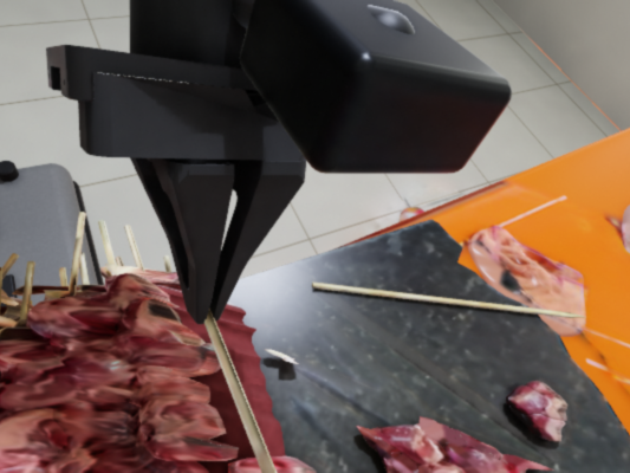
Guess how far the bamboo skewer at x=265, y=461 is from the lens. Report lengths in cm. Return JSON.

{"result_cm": 15.0}

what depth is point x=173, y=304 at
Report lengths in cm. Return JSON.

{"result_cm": 26.1}

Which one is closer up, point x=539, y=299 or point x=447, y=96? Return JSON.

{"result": "point x=447, y=96"}

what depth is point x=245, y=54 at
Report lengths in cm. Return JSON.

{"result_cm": 9.6}

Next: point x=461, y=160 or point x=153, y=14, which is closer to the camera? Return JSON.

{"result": "point x=461, y=160"}

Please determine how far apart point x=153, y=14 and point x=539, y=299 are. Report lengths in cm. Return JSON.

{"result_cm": 49.0}

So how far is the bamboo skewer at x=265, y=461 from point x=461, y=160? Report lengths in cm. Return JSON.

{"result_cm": 11.7}

